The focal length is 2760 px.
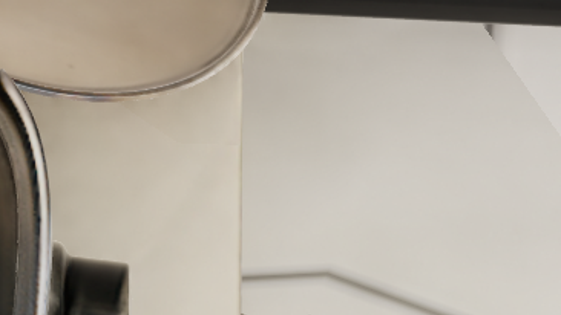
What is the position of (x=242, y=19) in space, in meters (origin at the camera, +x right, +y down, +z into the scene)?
(-0.013, -0.049, 0.982)

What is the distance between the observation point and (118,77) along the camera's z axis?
0.937m

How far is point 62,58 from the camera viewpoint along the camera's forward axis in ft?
3.066

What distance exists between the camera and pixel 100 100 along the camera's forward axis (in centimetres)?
92.3

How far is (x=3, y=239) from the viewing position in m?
0.841

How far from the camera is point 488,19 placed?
1907mm

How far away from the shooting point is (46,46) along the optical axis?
93.7cm

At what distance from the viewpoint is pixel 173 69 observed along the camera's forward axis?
95.1 cm

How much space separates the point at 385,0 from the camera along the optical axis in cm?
188.1

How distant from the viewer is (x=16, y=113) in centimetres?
85.7

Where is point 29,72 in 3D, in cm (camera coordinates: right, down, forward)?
(-8.4, -2.8, 92.0)

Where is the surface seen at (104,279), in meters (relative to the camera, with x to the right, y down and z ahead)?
(-0.055, 0.038, 0.862)
